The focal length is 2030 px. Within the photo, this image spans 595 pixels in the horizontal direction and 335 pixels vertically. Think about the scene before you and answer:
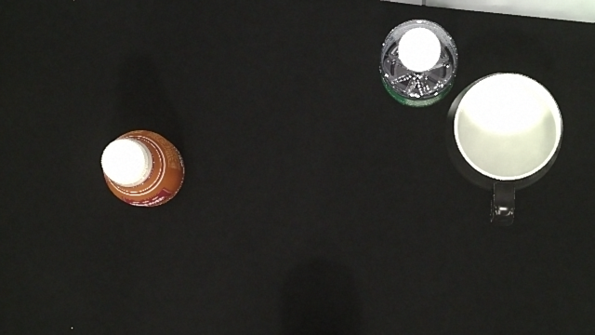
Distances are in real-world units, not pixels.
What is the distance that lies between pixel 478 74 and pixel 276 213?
199 mm

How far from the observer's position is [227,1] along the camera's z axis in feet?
5.468

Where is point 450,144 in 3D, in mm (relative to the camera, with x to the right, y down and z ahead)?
(120, -18, 1593)

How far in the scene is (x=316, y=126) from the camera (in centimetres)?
165.8

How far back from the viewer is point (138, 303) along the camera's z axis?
5.440 feet

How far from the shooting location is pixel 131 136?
1.565m

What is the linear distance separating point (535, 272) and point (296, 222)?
198 mm

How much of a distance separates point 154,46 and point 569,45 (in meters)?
0.338

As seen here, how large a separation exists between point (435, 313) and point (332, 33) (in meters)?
0.242

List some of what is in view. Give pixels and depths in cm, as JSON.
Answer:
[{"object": "clear water bottle", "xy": [429, 49], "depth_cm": 147.8}, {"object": "black mug", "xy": [517, 131], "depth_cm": 164.3}, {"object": "orange coffee bottle", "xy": [134, 174], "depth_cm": 149.6}]

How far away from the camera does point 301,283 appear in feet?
5.419

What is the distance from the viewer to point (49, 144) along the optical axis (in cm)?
166.9

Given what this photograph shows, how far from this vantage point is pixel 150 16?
1.669 meters

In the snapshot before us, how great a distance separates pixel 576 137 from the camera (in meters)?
1.646

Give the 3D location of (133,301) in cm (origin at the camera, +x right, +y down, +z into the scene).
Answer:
(-13.4, 11.0, 165.8)
